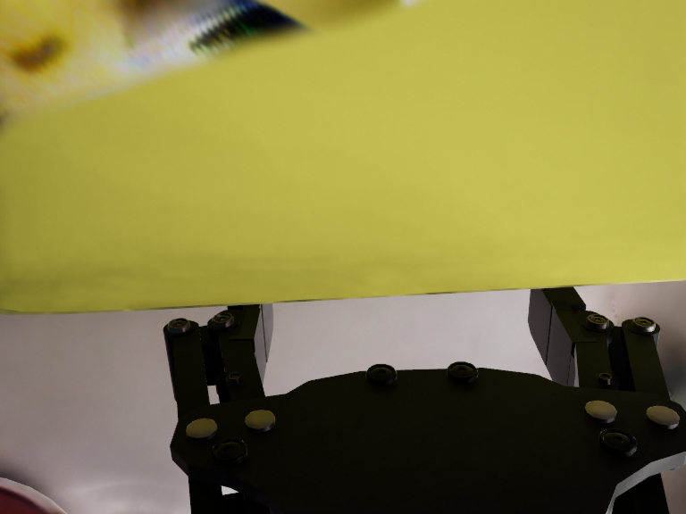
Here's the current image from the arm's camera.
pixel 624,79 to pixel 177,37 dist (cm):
9.8
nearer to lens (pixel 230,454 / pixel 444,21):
pixel 230,454
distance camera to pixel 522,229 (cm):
15.3
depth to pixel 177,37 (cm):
13.6
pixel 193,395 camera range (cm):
13.6
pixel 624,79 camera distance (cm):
15.8
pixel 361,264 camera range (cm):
14.5
